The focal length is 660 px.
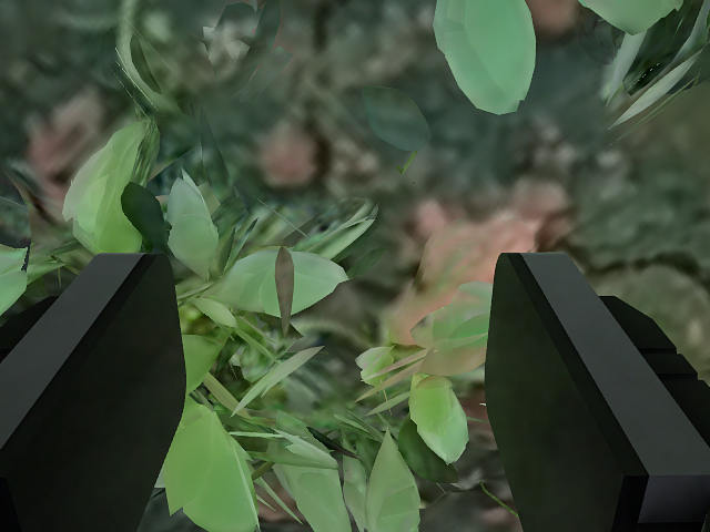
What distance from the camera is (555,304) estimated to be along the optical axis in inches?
2.41

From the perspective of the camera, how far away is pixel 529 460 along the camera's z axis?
63 millimetres

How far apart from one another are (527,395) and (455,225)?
9.0 centimetres

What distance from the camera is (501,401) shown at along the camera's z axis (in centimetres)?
7.4

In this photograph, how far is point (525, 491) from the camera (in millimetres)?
64

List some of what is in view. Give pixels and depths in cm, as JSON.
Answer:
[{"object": "small green weed", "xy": [488, 72], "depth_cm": 10.9}]

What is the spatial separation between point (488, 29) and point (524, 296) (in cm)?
5.8

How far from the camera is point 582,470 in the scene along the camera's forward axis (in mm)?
49

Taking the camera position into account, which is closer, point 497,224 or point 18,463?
point 18,463

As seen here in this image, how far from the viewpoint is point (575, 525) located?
5.0 cm

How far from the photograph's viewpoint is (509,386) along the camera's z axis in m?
0.07

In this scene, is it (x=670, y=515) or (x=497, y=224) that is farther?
(x=497, y=224)

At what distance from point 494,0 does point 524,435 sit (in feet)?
0.23

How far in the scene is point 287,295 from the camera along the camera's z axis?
9.2cm

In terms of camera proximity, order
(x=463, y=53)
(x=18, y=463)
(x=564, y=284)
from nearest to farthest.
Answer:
(x=18, y=463)
(x=564, y=284)
(x=463, y=53)

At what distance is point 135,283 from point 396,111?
0.09m

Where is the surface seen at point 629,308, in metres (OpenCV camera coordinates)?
(0.028, 0.004, 0.069)

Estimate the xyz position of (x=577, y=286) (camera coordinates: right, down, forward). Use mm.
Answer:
(22, 2, 64)
